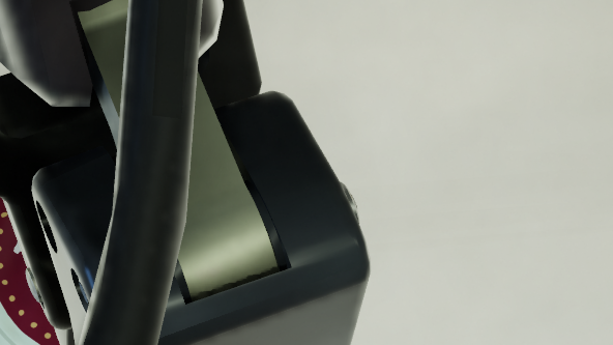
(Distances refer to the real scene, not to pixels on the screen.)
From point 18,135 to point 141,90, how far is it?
0.108 m

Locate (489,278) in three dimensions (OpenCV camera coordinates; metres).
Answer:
(0.032, 0.019, 0.489)

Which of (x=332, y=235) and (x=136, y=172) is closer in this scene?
(x=136, y=172)

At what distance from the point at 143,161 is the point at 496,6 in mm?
315

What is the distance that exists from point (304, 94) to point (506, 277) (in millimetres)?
50

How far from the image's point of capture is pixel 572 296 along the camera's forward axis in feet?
1.600

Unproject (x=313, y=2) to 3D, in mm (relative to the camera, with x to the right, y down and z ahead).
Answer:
(1, -31, 509)

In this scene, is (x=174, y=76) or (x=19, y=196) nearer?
(x=174, y=76)

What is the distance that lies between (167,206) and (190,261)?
0.225ft

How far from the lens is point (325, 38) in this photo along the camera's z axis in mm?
506

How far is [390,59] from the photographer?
50.5 cm

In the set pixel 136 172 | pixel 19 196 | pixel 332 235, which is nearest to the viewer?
pixel 136 172

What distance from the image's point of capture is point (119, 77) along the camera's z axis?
0.898ft

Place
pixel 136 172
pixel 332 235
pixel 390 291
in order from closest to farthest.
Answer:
pixel 136 172
pixel 332 235
pixel 390 291

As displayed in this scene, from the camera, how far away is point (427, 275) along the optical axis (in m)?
0.489

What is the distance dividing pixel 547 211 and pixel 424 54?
37mm

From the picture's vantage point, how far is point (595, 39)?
0.507 meters

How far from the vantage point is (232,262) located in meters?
0.268

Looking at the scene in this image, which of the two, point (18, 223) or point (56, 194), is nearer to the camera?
point (56, 194)

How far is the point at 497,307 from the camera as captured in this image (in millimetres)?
486

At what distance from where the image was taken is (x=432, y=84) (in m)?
0.503

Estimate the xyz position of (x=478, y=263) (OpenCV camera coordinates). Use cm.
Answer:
(3.0, 1.6, 49.0)
